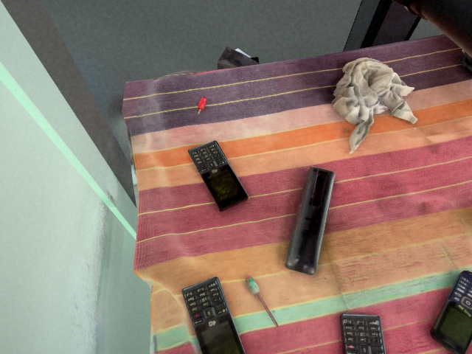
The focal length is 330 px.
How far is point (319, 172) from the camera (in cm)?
54.2
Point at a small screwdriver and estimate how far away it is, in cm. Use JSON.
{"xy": [253, 285], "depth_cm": 46.5}
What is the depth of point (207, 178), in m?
0.540
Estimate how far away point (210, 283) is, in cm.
46.5
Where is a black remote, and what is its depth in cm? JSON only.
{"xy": [306, 259], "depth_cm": 47.9}
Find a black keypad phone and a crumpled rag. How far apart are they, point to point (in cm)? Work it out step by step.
Black keypad phone: pixel (206, 319), depth ~ 44.2 cm
Crumpled rag: pixel (355, 98), depth ~ 61.6 cm
Offset across the image ~ 42.9 cm
Depth offset = 61.6 - 44.2 = 17.4 cm
Total distance = sqrt(offset across the image**2 + depth offset**2) = sqrt(42.9**2 + 17.4**2) = 46.3 cm
